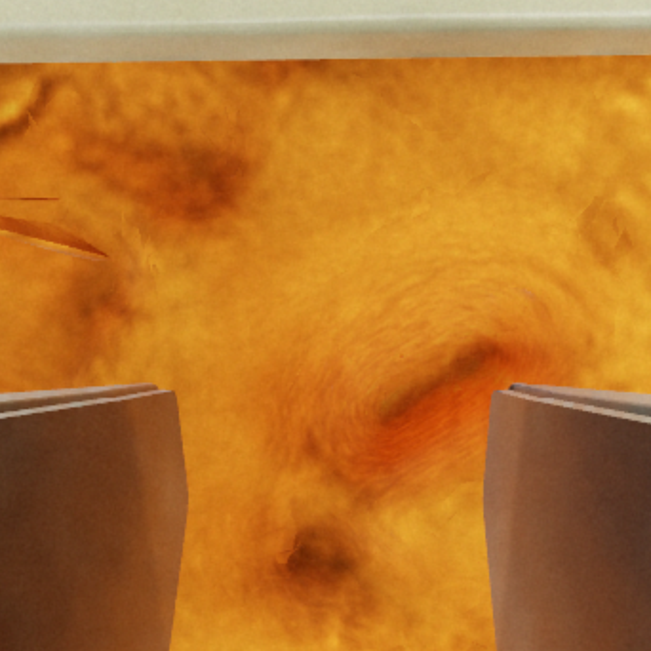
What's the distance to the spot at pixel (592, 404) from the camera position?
About 6.0 cm from the camera.
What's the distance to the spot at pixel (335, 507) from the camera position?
About 14.5 cm from the camera.
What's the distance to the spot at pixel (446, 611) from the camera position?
About 14.0 cm from the camera.
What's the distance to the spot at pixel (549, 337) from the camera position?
About 14.3 cm from the camera.
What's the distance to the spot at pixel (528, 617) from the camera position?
About 7.5 cm from the camera.
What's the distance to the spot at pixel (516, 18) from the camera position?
About 9.7 cm from the camera.
